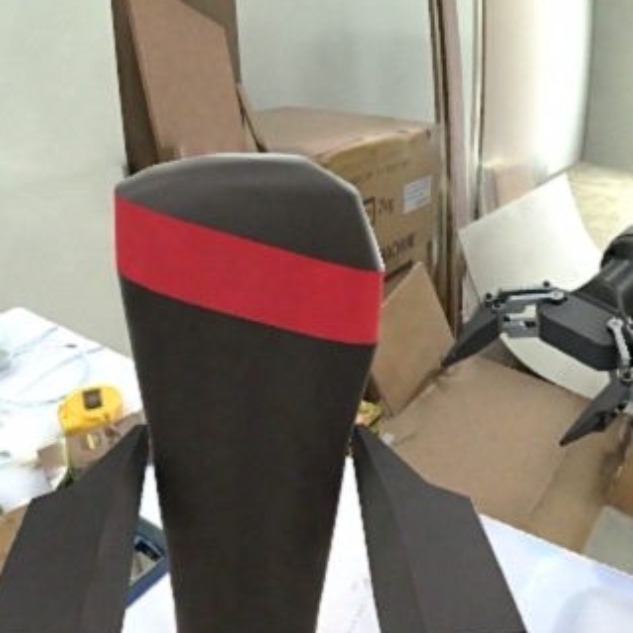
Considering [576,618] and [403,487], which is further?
[576,618]

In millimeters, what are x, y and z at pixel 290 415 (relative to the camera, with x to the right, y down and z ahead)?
(-4, 16, 96)

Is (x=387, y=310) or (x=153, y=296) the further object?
(x=387, y=310)

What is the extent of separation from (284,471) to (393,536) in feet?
0.09

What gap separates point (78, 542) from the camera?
0.07m

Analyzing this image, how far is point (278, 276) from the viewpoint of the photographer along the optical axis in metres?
0.09

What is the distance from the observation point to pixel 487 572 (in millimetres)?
70

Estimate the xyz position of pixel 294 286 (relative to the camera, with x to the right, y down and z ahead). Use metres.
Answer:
(-0.003, -0.004, 0.086)

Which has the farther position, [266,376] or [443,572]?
[266,376]

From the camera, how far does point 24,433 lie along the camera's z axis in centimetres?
53.8

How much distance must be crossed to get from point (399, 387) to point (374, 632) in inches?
58.74

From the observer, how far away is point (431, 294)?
1940 millimetres

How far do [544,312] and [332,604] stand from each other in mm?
255

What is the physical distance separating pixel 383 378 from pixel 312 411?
1.71 metres

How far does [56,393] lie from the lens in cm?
60.2

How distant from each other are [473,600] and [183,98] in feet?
3.74

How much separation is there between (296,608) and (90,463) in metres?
0.40

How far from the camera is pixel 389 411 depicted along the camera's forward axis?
1821 mm

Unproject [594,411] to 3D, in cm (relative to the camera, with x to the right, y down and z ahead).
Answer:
(17.0, 5.5, 33.3)

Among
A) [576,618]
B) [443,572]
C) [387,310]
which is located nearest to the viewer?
[443,572]

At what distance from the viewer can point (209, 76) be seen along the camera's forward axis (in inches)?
44.18

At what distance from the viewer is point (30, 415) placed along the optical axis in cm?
56.5

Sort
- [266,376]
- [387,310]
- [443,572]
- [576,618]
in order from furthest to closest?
1. [387,310]
2. [576,618]
3. [266,376]
4. [443,572]
